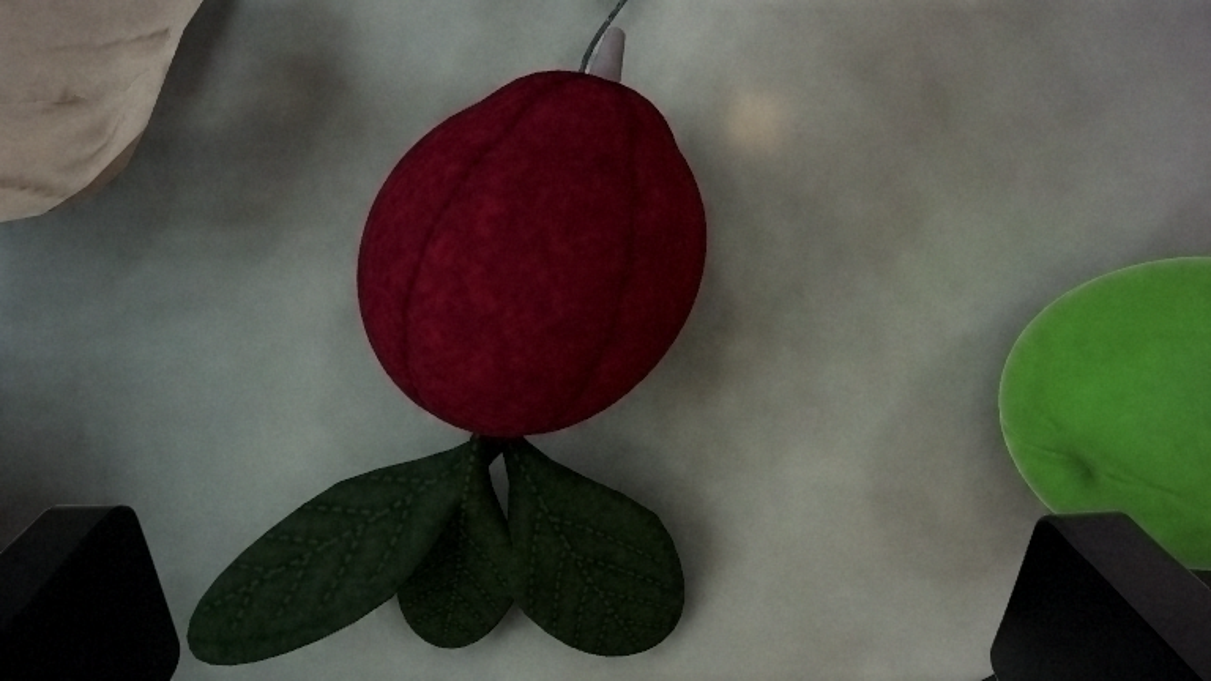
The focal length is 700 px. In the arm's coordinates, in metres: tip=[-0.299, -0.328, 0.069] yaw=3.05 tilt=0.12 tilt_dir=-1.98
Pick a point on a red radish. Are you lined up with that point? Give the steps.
Red radish: at (543, 175)
Spot straight below the gripper: (586, 372)
Gap right in the picture ≈ -0.007 m
Gap up in the picture ≈ 0.035 m
Picture right, in the arm's axes = (cos(yaw), sin(yaw)) = (cos(3.05), sin(3.05)) = (-0.996, 0.091)
Picture up, in the arm's axes = (-sin(yaw), cos(yaw)) = (-0.091, -0.996)
Move = gap right × picture right + gap up × picture up = -0.007 × (-0.996, 0.091) + 0.035 × (-0.091, -0.996) = (0.004, -0.035) m
Target = tip + move = (-0.299, -0.328) + (0.004, -0.035) = (-0.295, -0.363) m
Length of the move = √(0.004² + (-0.035)²) = 0.035 m
Lined up (within 0.02 m)? 0.035 ≥ 0.02, so no
